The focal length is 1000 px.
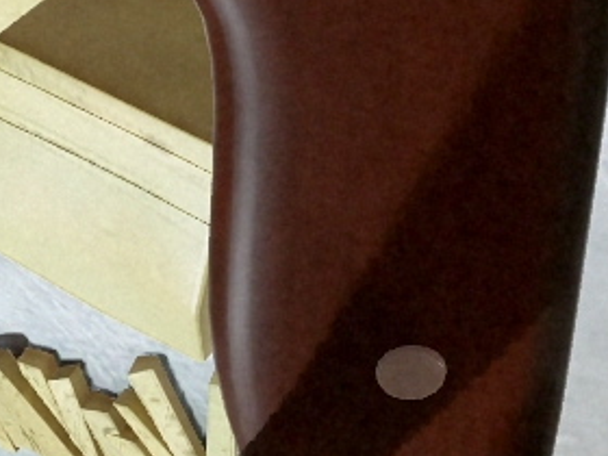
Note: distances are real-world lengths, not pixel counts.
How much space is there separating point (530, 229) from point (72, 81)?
4.83 inches

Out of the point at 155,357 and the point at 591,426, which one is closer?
the point at 591,426

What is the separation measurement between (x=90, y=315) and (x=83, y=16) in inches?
8.91

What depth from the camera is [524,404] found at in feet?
0.29

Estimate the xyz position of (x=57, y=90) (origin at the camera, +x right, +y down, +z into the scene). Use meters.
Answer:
(-0.044, -0.025, 0.183)

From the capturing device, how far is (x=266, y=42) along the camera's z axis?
2.68 inches

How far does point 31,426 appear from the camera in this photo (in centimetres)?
43.8

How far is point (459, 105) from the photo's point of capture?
0.229ft

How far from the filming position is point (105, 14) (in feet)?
0.65

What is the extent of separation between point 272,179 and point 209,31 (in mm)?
12

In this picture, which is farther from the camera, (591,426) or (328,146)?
(591,426)

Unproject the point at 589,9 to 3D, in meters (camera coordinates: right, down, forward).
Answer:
(0.019, -0.015, 0.066)

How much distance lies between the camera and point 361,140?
7.2 cm

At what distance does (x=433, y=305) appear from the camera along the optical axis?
8.0 cm

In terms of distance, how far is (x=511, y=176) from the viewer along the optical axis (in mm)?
73

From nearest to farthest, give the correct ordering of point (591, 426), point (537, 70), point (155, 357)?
point (537, 70), point (591, 426), point (155, 357)

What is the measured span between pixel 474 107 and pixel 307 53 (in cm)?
1.2

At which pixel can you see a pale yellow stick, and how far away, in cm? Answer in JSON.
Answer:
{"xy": [96, 407], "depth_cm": 42.6}
